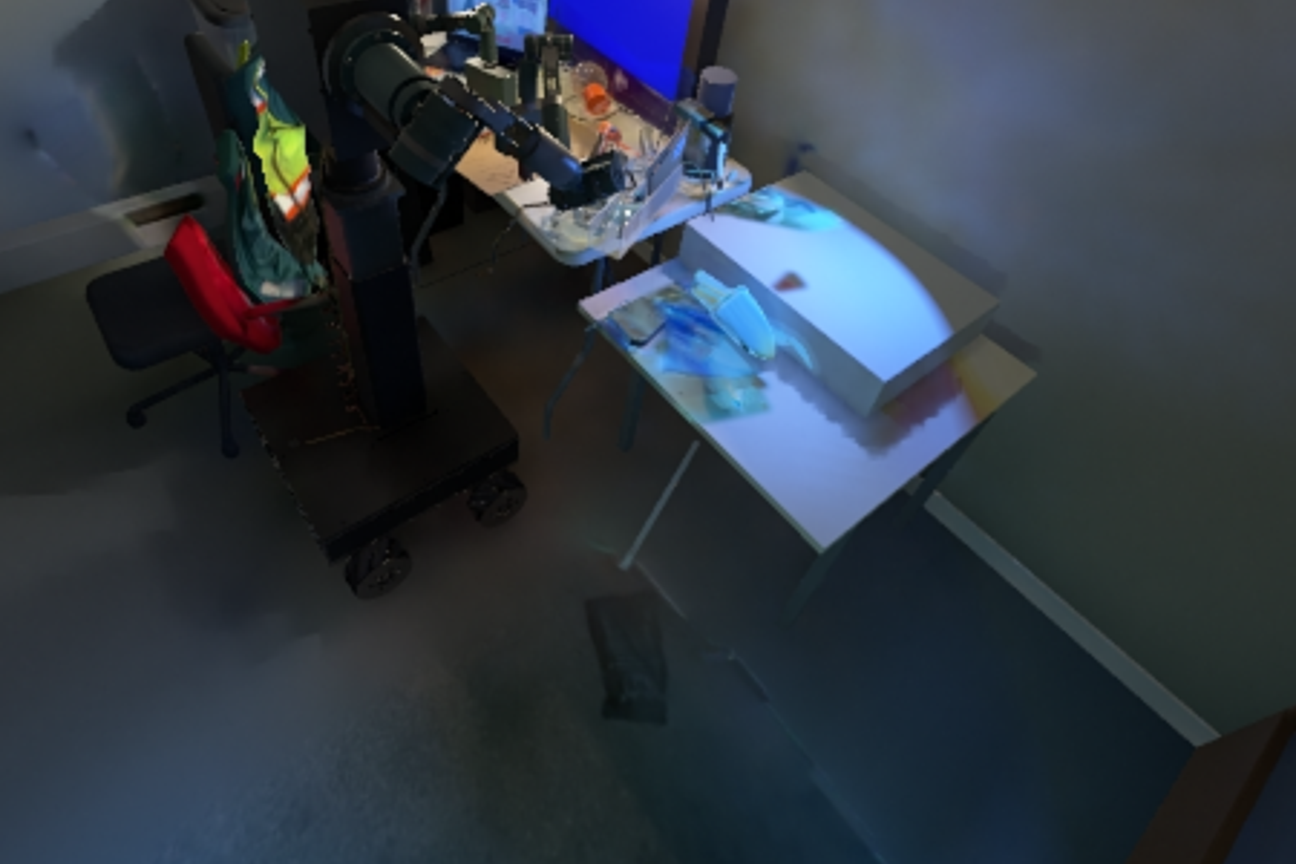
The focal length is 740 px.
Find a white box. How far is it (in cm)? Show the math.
Location: (917, 306)
Opposite edges: (742, 198), (938, 365)
Size in the image = √((938 − 742)² + (365 − 198)²) = 257 px
Real size ≈ 61.5 cm
Depth = focal length × real size / size in the image = 740 × 61.5 / 257 = 177.1 cm
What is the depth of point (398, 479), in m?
1.883
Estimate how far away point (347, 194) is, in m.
1.459
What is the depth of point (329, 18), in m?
1.123
